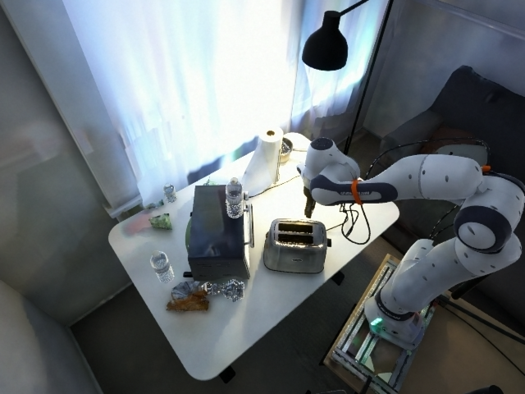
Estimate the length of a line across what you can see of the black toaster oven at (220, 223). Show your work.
Real size ≈ 39.5 cm
Edge pixels: (217, 280), (223, 184)
Size in pixels = √((223 - 217)² + (280 - 184)²) = 96 px
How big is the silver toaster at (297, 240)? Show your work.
Real size ≈ 22.5 cm
Edge pixels: (295, 273), (300, 219)
Size in pixels = √((300 - 295)² + (273 - 219)²) = 54 px
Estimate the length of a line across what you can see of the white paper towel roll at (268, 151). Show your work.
Real size ≈ 35.8 cm
Edge pixels: (253, 196), (278, 127)
Size in pixels = √((278 - 253)² + (196 - 127)²) = 73 px
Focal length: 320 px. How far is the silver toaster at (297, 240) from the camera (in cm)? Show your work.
Depth = focal length · real size / size in pixels = 320 · 22.5 / 54 = 133.3 cm
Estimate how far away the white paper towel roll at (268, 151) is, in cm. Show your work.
Depth = focal length · real size / size in pixels = 320 · 35.8 / 73 = 156.9 cm
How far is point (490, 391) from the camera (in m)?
0.718
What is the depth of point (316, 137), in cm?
263.0
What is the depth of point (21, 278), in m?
1.455
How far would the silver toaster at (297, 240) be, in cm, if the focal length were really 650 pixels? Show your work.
Depth = focal length · real size / size in pixels = 650 · 22.5 / 54 = 270.8 cm
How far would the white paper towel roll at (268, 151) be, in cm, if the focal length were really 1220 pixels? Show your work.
Depth = focal length · real size / size in pixels = 1220 · 35.8 / 73 = 598.3 cm
